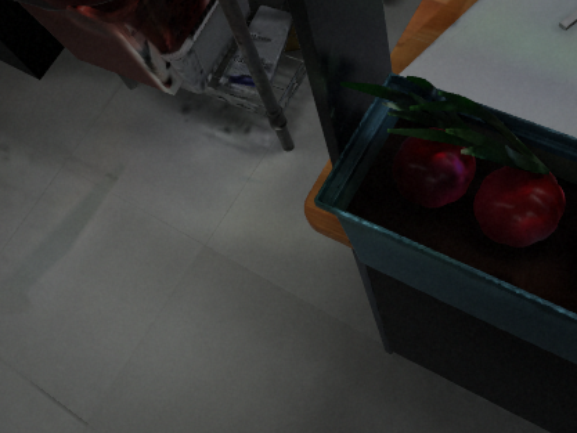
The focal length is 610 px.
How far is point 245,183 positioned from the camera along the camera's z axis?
123.9 centimetres

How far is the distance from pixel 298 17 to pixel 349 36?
55 mm

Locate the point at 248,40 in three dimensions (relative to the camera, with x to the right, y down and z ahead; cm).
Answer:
(-6.1, -26.4, 94.2)

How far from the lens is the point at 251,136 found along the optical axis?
4.197 feet

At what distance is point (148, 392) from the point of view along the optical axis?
1112 mm

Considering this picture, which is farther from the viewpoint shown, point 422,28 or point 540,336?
point 422,28

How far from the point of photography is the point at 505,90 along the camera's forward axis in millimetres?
506

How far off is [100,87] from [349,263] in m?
0.72

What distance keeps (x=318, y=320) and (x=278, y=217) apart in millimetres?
221

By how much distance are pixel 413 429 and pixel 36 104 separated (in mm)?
1094

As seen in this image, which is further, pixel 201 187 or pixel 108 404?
pixel 201 187

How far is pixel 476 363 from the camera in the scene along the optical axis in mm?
740

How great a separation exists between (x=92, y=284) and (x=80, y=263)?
0.06 m

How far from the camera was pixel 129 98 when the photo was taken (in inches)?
54.51

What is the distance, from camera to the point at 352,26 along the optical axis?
1.116 feet

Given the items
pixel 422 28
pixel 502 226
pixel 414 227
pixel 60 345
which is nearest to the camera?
pixel 502 226

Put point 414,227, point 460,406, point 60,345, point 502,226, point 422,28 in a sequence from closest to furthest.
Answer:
point 502,226 → point 414,227 → point 422,28 → point 460,406 → point 60,345

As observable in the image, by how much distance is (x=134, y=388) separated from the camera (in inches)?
44.12

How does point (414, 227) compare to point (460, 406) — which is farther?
point (460, 406)

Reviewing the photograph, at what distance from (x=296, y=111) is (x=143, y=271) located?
0.45 metres

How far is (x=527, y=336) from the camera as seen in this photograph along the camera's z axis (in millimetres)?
405

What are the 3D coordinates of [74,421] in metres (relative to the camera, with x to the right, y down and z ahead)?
(-0.402, 0.383, 1.120)

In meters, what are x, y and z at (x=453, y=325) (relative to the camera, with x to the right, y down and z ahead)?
(0.172, 0.115, 0.633)
